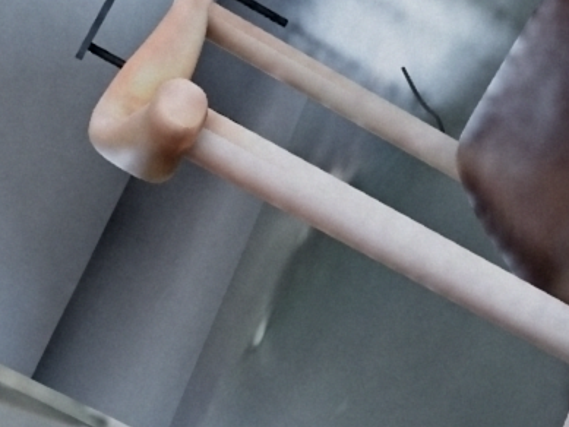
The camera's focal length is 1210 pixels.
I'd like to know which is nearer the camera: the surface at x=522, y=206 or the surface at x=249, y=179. the surface at x=249, y=179
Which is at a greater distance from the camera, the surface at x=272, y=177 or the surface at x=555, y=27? the surface at x=555, y=27
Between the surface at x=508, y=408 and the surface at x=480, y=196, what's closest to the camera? the surface at x=480, y=196
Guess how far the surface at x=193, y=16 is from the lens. 91.2 centimeters
